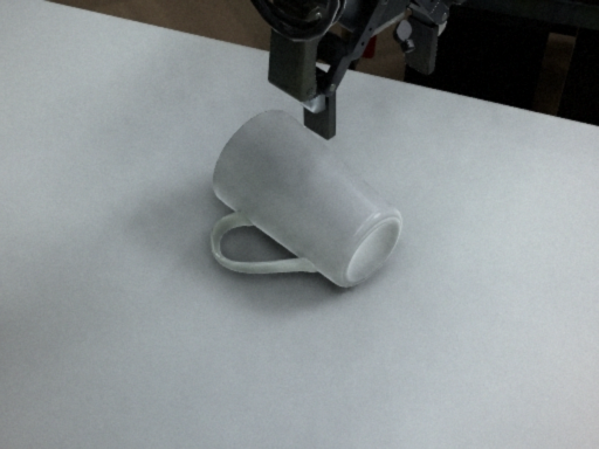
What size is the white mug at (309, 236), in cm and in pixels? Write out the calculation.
Real size: about 13.9 cm
Opposite edges: (218, 156), (360, 282)
Apparent size = sqrt((360 - 218)^2 + (282 - 156)^2) = 190 px
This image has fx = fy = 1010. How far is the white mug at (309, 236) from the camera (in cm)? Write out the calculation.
Depth = focal length * real size / apparent size = 1010 * 13.9 / 190 = 73.9 cm
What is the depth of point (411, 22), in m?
0.646
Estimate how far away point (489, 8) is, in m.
0.948
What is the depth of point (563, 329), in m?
0.724
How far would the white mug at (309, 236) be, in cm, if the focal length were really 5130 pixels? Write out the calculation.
Depth = focal length * real size / apparent size = 5130 * 13.9 / 190 = 375.3 cm
